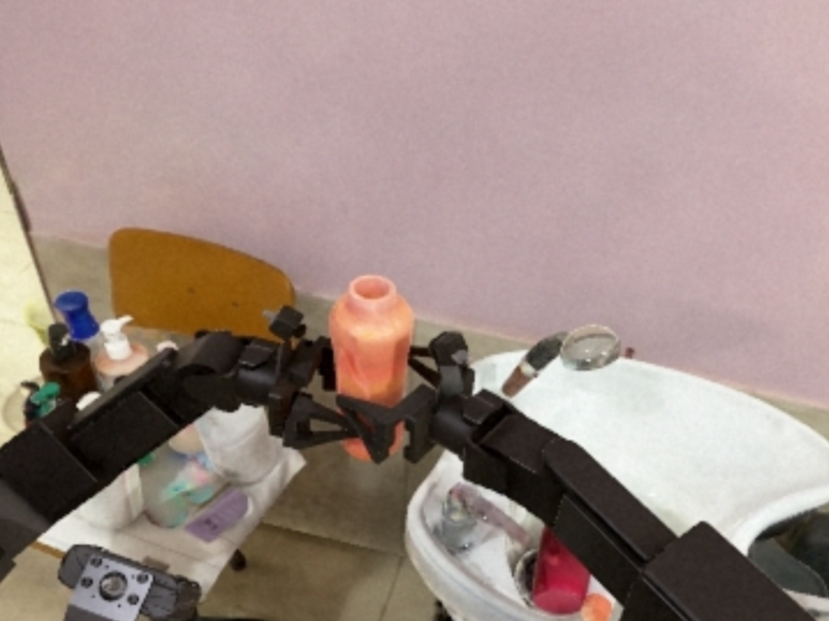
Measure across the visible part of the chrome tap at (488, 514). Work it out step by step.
Actual size ≈ 10.7 cm
Opposite edges: (447, 494), (532, 537)
Size in the image = √((532 - 447)² + (537 - 494)²) = 95 px
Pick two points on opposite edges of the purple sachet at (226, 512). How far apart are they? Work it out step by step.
Actual size ≈ 9.7 cm
Opposite edges: (199, 533), (247, 497)
Size in the image = √((247 - 199)² + (533 - 497)²) = 60 px
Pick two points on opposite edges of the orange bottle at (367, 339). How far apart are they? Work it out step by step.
Actual size ≈ 7.7 cm
Opposite edges: (331, 335), (409, 344)
Size in the image = √((409 - 331)² + (344 - 335)²) = 79 px
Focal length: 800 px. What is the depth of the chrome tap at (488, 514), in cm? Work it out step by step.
Depth = focal length · actual size / size in the image = 800 · 10.7 / 95 = 90.1 cm
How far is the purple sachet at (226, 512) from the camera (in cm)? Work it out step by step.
Depth = focal length · actual size / size in the image = 800 · 9.7 / 60 = 129.3 cm
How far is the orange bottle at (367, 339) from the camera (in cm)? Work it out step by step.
Depth = focal length · actual size / size in the image = 800 · 7.7 / 79 = 78.0 cm
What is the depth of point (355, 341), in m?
0.78
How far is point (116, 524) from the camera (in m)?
1.28
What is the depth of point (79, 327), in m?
1.30
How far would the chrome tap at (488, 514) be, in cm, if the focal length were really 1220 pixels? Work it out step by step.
Depth = focal length · actual size / size in the image = 1220 · 10.7 / 95 = 137.4 cm
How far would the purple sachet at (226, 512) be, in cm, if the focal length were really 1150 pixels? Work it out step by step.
Depth = focal length · actual size / size in the image = 1150 · 9.7 / 60 = 185.9 cm
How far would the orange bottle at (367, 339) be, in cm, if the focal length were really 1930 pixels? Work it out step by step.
Depth = focal length · actual size / size in the image = 1930 · 7.7 / 79 = 188.1 cm
